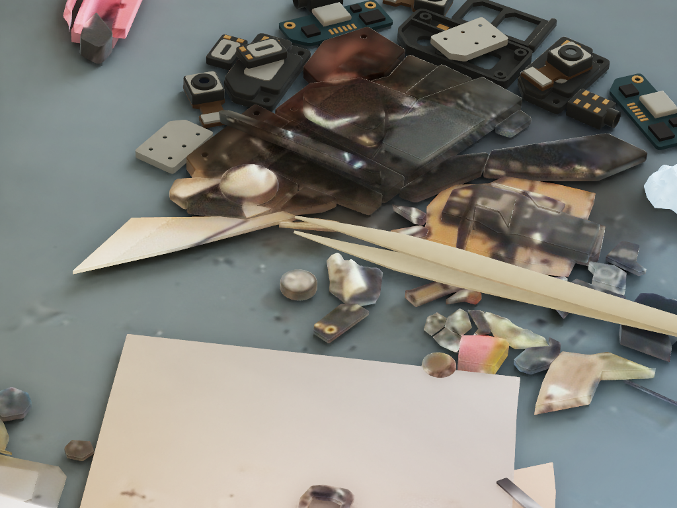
Which is further into the scene, the flat beige fragment @ (561, 378) or the spot at (446, 104)?
A. the spot at (446, 104) B. the flat beige fragment @ (561, 378)
A
is the beige tweezers @ (479, 276) closer than 20 centimetres to the camera
A. Yes B. No
B
Based on this photo, what's the distance between the spot at (487, 229) and the spot at (291, 277)?
A. 8 centimetres B. 5 centimetres
B
Estimate depth: the spot at (295, 52).
A. 83 centimetres B. 56 centimetres
B
Need depth of the spot at (651, 116) from the camera.
A. 12 centimetres B. 20 centimetres C. 33 centimetres D. 54 centimetres
D
how far is it the flat beige fragment @ (561, 378) to the beige tweezers @ (479, 276)
A. 3 centimetres B. 2 centimetres C. 1 centimetre D. 6 centimetres
A
Does the spot at (291, 277) fall at a range of less than 30 centimetres from the camera?
A. Yes B. No
B
Depth of the spot at (487, 229) from the viewer?
A. 23 centimetres B. 50 centimetres
B
